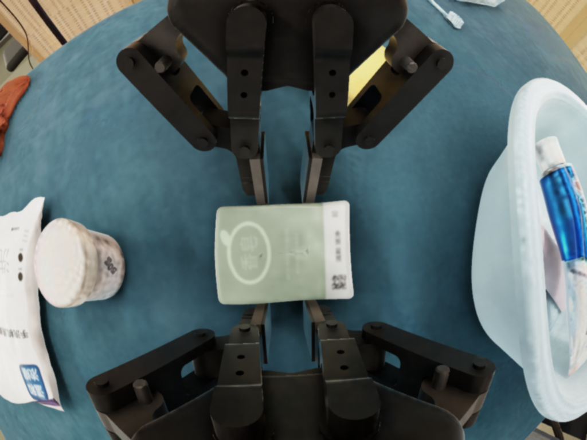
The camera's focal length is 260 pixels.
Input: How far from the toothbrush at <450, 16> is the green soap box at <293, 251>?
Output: Straight line: 359 millimeters.
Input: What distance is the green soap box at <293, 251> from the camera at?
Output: The depth is 132 millimeters.
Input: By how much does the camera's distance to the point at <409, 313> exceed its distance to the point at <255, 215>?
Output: 24 millimeters more distance.
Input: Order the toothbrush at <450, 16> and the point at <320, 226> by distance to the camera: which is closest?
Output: The nearer one is the point at <320, 226>.
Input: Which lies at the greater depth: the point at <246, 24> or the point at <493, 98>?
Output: I think the point at <493, 98>.
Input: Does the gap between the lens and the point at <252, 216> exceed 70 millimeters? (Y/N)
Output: Y
